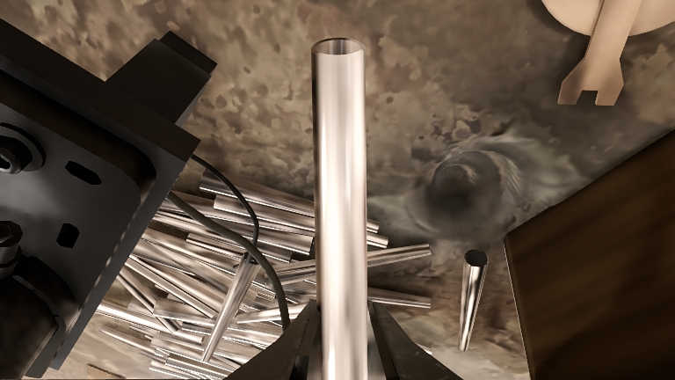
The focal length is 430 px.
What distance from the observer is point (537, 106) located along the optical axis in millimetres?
288

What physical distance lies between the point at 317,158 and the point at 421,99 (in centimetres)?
22.2

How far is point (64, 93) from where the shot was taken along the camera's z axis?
0.118 meters

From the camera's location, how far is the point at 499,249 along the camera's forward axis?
380mm

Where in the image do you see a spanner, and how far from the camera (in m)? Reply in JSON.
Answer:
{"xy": [605, 40], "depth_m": 0.241}

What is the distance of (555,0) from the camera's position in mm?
235

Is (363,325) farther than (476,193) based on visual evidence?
No

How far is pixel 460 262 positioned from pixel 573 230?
111mm

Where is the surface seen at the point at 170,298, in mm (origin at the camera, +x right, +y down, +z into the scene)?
(-195, 127, 501)

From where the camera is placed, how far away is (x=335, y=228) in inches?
4.02

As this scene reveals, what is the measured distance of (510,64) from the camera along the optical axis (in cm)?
27.3

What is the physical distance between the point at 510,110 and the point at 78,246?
264mm

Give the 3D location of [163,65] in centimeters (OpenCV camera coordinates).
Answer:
(-11.0, -7.9, 27.2)

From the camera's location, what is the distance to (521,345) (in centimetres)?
46.9

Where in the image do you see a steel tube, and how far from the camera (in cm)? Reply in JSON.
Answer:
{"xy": [471, 278], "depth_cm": 38.3}

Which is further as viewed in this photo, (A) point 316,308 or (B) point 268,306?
(B) point 268,306

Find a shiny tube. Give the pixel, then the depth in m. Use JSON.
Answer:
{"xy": [348, 332], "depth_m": 0.126}

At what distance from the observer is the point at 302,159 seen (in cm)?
35.1

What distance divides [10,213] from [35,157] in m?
0.037

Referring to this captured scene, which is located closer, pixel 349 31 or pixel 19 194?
pixel 19 194
